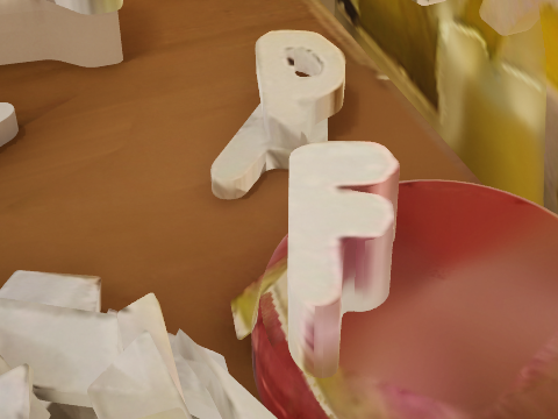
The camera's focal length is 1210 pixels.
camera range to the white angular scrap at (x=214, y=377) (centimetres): 28.9
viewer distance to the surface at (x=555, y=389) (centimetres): 28.5
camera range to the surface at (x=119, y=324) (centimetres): 30.2
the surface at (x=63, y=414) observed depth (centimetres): 29.6
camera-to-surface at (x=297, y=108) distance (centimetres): 39.4
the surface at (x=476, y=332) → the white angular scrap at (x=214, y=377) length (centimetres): 6.5
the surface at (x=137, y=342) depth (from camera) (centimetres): 29.2
